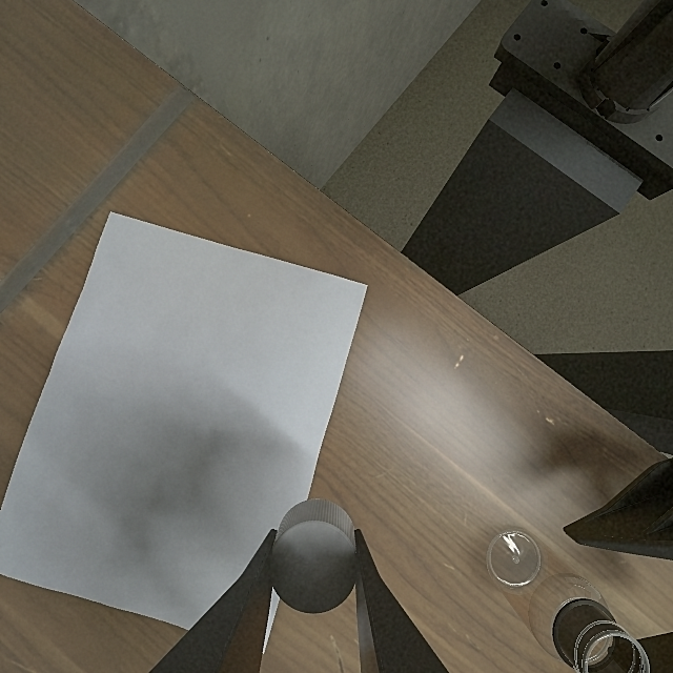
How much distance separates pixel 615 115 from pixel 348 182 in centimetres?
104.9

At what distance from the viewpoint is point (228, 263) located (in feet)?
0.742

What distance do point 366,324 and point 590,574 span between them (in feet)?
0.841

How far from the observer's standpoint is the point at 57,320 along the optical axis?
0.728 feet

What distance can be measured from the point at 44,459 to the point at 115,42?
347mm

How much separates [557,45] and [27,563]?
57.1cm

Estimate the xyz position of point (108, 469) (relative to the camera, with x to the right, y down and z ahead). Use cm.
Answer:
(-17.1, 10.0, 21.1)

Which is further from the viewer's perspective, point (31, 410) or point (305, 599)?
point (31, 410)

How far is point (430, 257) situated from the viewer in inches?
19.56

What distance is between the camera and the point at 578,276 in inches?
44.87

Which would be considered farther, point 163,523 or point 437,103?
point 437,103

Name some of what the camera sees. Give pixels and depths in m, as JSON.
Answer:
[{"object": "white paper", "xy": [191, 325], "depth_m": 0.220}, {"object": "clear bottle", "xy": [559, 611], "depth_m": 0.155}]

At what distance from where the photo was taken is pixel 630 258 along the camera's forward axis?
1151 millimetres

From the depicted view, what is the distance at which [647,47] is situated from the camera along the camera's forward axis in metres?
0.187

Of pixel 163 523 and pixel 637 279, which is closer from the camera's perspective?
pixel 163 523

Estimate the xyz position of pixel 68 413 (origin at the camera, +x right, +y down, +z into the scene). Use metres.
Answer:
(-0.203, 0.058, 0.213)

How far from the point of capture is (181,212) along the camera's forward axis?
9.11 inches

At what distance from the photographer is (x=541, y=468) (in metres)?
0.221
